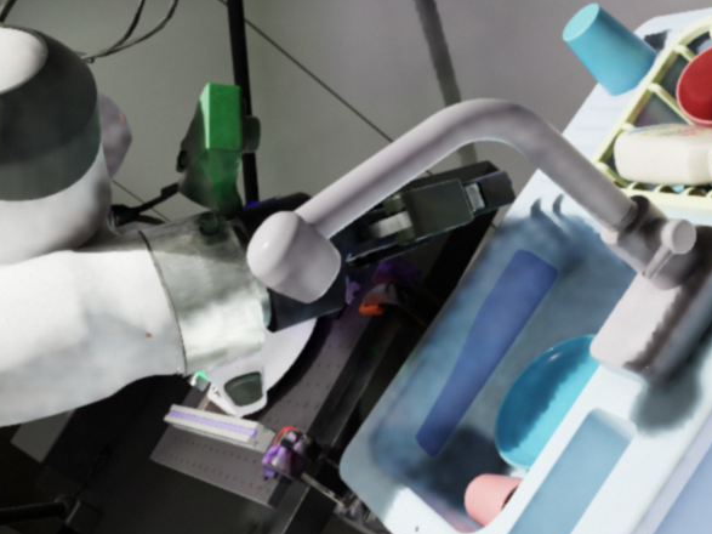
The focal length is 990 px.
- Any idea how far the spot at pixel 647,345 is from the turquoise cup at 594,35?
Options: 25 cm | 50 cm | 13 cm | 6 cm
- 25 cm
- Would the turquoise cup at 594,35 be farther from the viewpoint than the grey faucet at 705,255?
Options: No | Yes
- Yes
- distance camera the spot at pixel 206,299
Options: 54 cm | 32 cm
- 54 cm
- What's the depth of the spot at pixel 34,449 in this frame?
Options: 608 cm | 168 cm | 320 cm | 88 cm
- 168 cm
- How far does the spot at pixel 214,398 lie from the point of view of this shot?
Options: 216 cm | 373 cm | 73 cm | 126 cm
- 126 cm
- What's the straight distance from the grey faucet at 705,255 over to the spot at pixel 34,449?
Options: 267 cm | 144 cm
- 144 cm
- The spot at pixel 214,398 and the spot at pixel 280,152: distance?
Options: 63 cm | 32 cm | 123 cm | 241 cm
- 123 cm
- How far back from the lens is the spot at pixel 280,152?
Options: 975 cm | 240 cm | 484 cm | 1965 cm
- 240 cm
